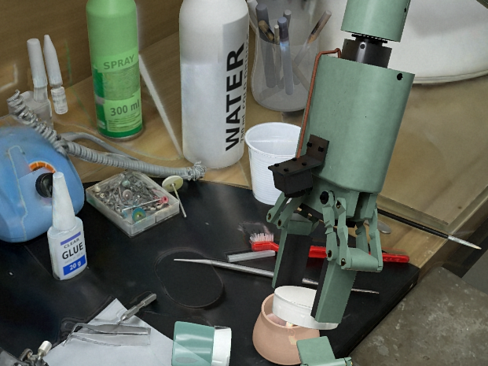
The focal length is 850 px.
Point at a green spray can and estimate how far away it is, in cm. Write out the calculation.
Pixel: (122, 108)
Edge pixels: (91, 70), (139, 68)
Size in the image = √((139 − 91)² + (70 − 68)²) = 48 px
Real size ≈ 5.8 cm
Distance from the camera = focal length × real size / size in the image = 850 × 5.8 / 48 = 102.7 cm
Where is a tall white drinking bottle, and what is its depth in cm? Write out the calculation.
Pixel: (224, 99)
Edge pixels: (180, 84), (246, 84)
Size in the image = 246 − 180 = 66 px
Real size ≈ 7.7 cm
Distance from the camera = focal length × real size / size in the image = 850 × 7.7 / 66 = 99.2 cm
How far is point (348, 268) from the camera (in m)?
0.63
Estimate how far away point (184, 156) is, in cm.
106.1
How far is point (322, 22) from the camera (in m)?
1.08
